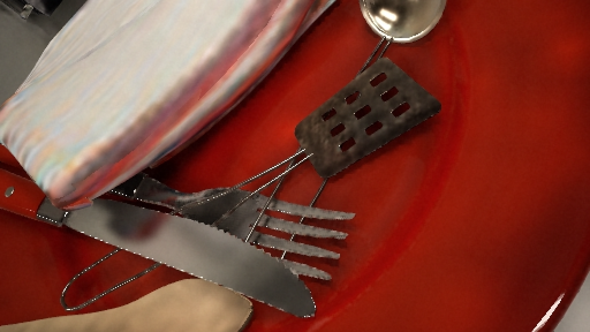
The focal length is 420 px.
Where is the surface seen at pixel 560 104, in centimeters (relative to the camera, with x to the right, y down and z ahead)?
(6.5, -1.5, 10.5)

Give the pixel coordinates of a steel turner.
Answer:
(324, 152)

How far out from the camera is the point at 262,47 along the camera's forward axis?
0.545 ft

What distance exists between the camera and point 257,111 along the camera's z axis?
0.567 feet

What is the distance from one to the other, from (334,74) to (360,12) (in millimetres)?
31

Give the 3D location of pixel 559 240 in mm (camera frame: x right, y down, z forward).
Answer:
(56, 16, 90)

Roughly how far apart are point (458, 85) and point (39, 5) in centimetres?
79.5

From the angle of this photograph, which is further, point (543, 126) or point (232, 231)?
point (232, 231)

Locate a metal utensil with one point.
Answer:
[112,223]

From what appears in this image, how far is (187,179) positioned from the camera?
6.86 inches

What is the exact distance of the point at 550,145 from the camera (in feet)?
0.333

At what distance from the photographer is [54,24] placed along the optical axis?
0.834m

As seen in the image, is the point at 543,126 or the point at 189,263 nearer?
the point at 543,126

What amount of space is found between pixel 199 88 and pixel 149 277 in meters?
0.075

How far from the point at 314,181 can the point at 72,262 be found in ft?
0.358

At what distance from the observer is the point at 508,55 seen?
121 millimetres

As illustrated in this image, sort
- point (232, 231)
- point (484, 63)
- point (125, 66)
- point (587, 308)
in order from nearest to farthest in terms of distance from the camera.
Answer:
point (587, 308), point (484, 63), point (232, 231), point (125, 66)

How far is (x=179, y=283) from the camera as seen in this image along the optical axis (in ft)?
0.485

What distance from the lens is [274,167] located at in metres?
0.150
